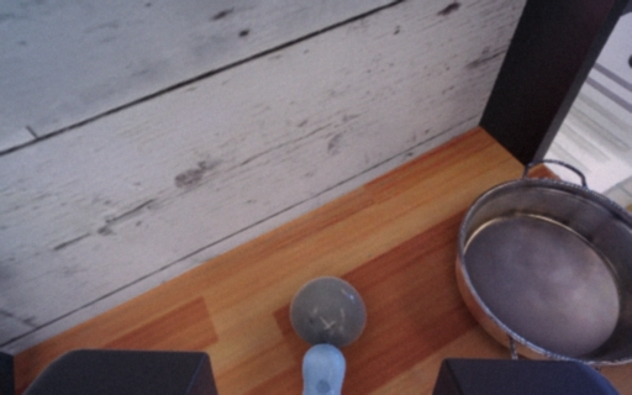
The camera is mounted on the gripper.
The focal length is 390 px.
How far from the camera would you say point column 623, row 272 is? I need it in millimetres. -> About 205 mm
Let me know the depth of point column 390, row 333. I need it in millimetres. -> About 201 mm
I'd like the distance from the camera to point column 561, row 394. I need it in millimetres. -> About 44 mm
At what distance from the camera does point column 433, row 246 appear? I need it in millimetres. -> About 227 mm
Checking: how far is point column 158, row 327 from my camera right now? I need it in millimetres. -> About 211 mm
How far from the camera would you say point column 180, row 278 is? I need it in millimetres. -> About 227 mm
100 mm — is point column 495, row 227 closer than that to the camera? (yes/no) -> No
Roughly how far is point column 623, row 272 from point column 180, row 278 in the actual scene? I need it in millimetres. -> About 243 mm
